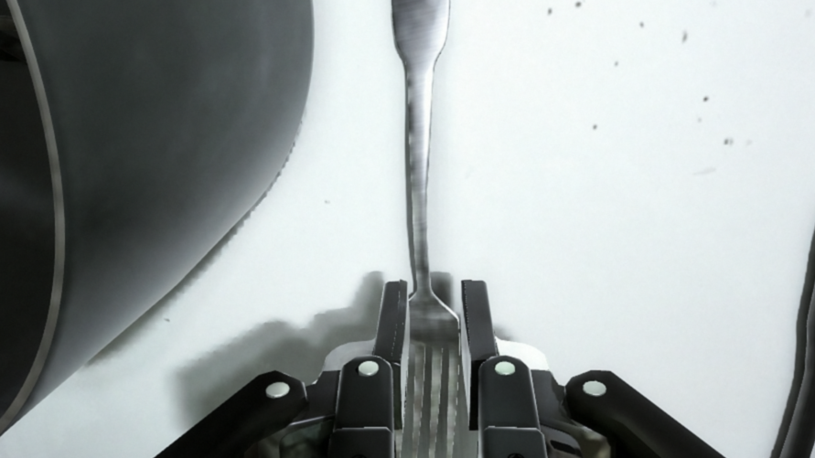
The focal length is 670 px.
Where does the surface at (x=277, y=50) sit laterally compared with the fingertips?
left 0.040 m
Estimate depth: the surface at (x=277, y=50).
roughly 0.170 m
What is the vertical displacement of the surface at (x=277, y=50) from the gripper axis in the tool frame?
up 0.074 m
